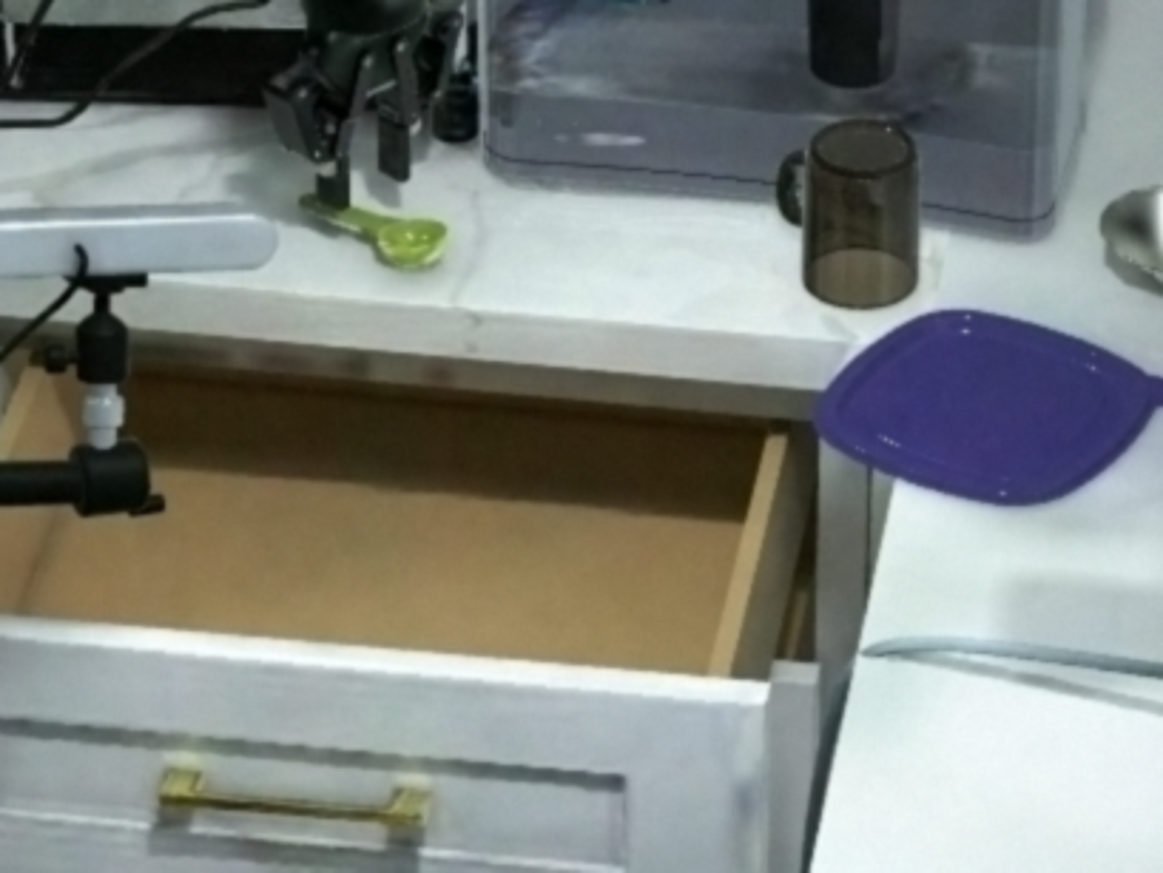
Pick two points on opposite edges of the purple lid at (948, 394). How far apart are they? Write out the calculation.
Physical size ≈ 17.0 cm
Opposite edges: (850, 362), (1122, 453)
Size in pixels = sqrt((1122 - 850)^2 + (453 - 362)^2) = 287 px
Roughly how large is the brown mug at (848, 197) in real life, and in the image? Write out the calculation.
Physical size ≈ 10.9 cm
Opposite edges: (848, 120), (848, 309)
Size in pixels = 309 - 120 = 189 px
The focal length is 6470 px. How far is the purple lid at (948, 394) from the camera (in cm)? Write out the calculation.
Distance from the camera = focal length * physical size / size in pixels = 6470 * 17.0 / 287 = 383.2 cm
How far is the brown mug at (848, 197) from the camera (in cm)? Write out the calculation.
Distance from the camera = focal length * physical size / size in pixels = 6470 * 10.9 / 189 = 373.1 cm
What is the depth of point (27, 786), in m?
3.64
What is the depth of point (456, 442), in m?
4.00
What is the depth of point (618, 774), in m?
3.56
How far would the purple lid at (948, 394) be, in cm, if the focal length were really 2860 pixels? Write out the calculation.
Distance from the camera = focal length * physical size / size in pixels = 2860 * 17.0 / 287 = 169.4 cm
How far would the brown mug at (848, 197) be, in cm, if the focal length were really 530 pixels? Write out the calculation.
Distance from the camera = focal length * physical size / size in pixels = 530 * 10.9 / 189 = 30.6 cm
